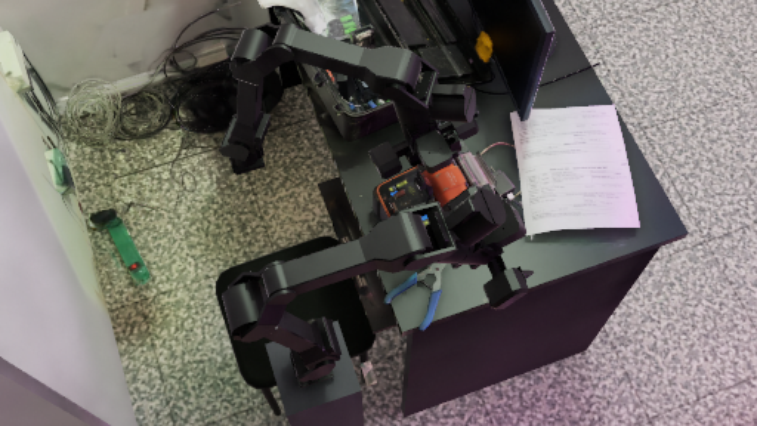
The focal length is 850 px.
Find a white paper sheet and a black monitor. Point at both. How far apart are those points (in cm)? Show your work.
White paper sheet: pixel (569, 151), depth ≈ 169.5 cm
Black monitor: pixel (521, 19), depth ≈ 154.0 cm
Offset across the image ≈ 26.0 cm
Depth offset = 169.5 - 154.0 = 15.5 cm
Distance = sqrt(offset across the image^2 + depth offset^2) = sqrt(26.0^2 + 15.5^2) = 30.3 cm
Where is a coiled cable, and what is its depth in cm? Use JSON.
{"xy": [110, 122], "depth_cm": 256.2}
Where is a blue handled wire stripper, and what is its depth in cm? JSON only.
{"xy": [391, 298], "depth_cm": 158.0}
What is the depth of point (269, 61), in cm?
133.5
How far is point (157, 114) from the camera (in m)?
2.63
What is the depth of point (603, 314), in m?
2.05
